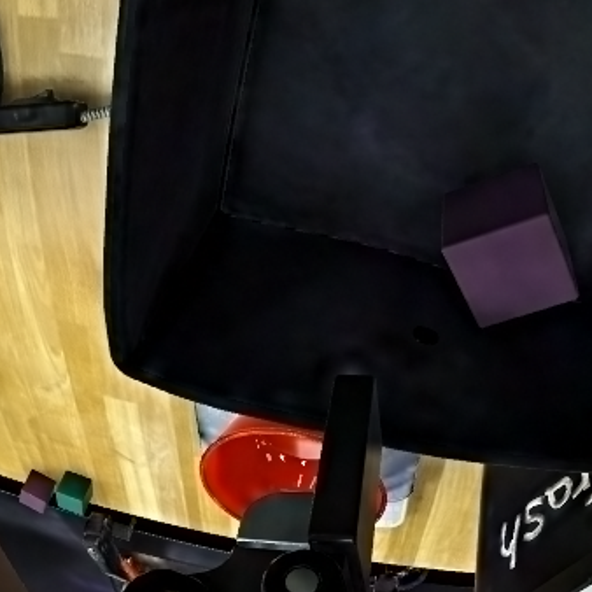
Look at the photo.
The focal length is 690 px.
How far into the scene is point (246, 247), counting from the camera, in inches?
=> 7.4in
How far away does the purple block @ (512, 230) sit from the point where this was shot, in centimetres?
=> 14.3cm
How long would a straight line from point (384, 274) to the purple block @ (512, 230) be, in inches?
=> 1.9in
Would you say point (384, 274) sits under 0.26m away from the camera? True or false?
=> true
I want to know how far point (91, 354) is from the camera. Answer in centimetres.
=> 47.9cm
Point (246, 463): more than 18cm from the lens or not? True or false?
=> true
